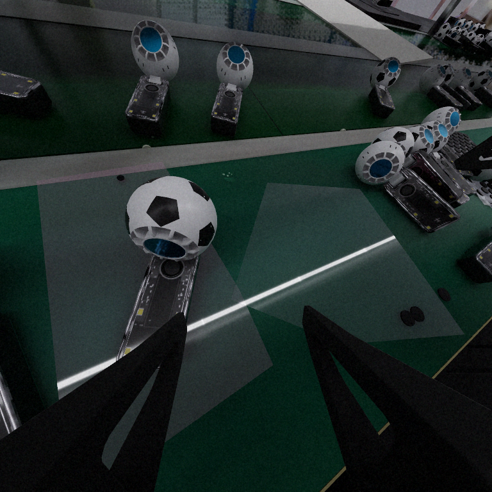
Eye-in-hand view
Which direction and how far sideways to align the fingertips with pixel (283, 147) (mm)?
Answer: right 79 mm
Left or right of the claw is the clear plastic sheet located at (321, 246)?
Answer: right
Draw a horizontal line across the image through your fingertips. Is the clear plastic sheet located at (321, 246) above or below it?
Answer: above
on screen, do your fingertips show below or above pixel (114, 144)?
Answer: below
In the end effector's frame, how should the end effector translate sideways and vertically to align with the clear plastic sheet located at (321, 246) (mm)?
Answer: right 106 mm, down 18 mm
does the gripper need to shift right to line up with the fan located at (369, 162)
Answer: yes
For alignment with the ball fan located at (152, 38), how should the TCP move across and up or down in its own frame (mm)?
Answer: left 120 mm, up 242 mm
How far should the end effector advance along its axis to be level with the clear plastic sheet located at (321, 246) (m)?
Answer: 0.136 m
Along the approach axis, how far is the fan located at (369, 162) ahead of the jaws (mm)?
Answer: 229 mm
